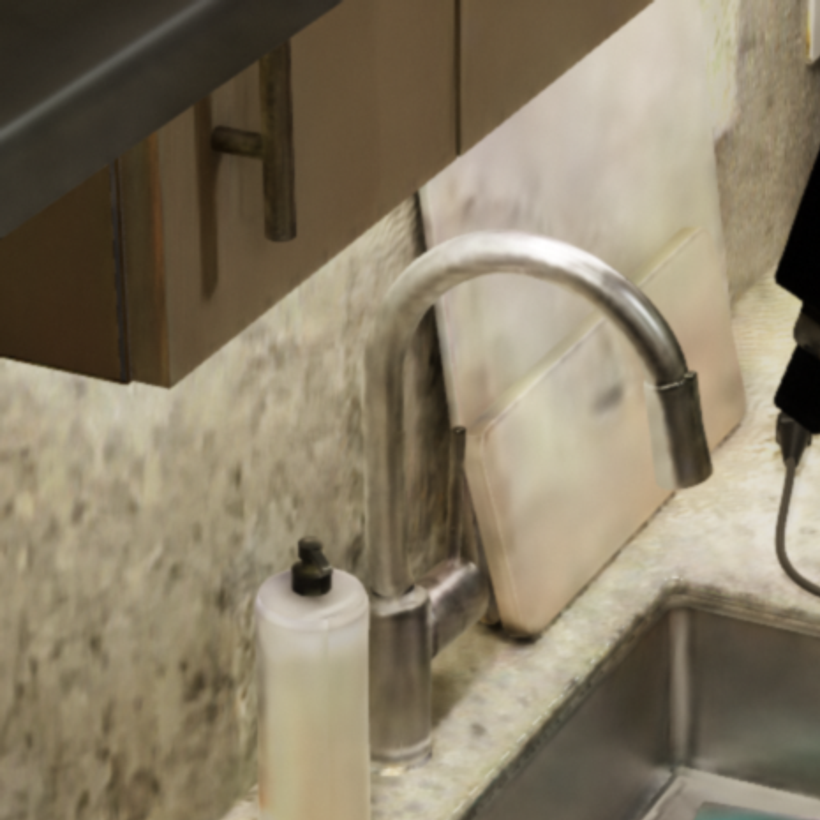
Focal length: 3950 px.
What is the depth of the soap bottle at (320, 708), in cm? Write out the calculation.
Physical size ≈ 6.3 cm
Opposite edges: (257, 710), (368, 708)
Size in the image = √((368 - 257)² + (710 - 708)²) = 111 px
Depth = focal length × physical size / size in the image = 3950 × 6.3 / 111 = 224.2 cm
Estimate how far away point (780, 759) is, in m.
2.628
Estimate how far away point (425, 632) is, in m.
2.367
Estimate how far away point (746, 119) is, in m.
2.931
